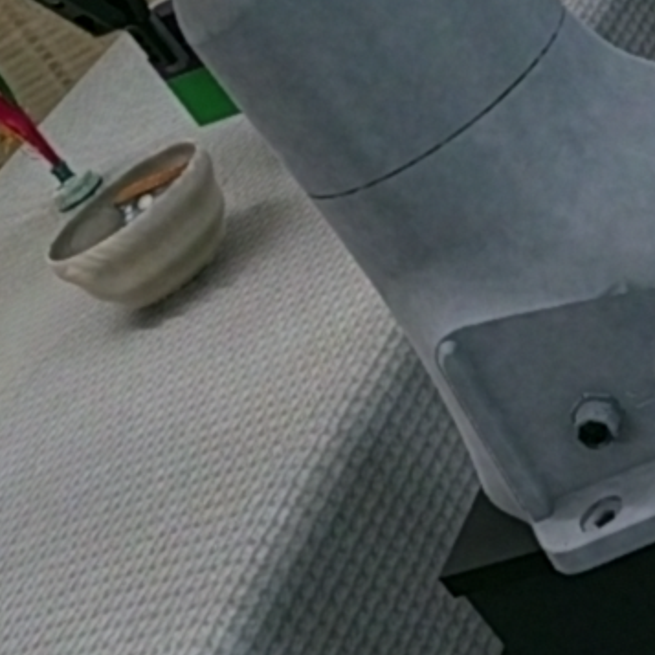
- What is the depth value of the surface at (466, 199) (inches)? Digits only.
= 25.6
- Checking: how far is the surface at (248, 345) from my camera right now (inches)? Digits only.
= 41.2
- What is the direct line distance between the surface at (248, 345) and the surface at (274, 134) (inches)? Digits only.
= 15.2
